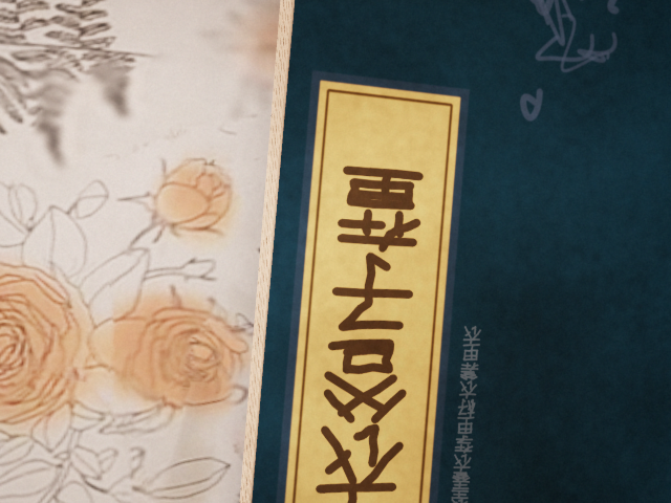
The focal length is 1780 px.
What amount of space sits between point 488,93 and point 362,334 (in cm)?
6.1

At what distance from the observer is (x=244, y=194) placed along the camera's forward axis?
42.2cm

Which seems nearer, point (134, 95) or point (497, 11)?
point (497, 11)

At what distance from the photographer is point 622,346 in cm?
40.3

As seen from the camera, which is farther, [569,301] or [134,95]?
[134,95]

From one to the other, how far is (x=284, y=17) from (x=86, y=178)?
2.70 inches

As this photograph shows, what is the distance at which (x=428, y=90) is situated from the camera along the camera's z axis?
392mm

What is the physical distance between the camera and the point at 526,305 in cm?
39.7

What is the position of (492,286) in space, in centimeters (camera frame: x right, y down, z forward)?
(3.5, 0.8, 39.5)

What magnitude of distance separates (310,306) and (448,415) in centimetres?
3.9

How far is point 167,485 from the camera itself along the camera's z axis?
0.419m

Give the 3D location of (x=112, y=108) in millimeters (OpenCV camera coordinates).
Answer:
(-53, -34, 426)

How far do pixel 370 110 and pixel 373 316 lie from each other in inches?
1.77

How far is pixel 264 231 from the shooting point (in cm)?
39.1

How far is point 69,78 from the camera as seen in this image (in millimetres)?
427

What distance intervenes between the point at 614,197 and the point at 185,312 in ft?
0.341

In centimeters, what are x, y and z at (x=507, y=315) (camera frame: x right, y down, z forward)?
(3.8, 1.4, 39.6)

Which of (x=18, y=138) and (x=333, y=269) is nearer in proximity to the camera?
(x=333, y=269)

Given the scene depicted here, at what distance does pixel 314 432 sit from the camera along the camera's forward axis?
0.384m

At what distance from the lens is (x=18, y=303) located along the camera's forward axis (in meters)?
0.425

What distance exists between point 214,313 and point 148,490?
0.146 ft
